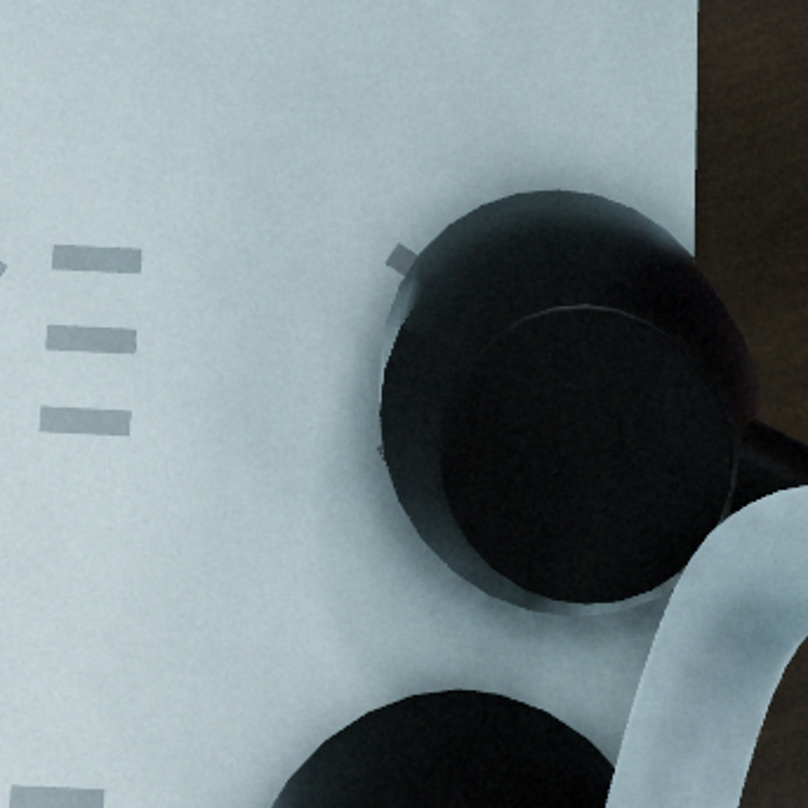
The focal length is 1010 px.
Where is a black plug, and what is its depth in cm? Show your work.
Position in the image: (583, 309)
Edge pixels: (428, 546), (722, 304)
Size in pixels = √((722 - 428)² + (546 - 304)²) = 381 px
True size ≈ 2.6 cm
Depth = focal length · true size / size in pixels = 1010 · 2.6 / 381 = 6.9 cm
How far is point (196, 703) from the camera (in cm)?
7.6
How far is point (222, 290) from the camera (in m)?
0.080
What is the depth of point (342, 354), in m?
0.079
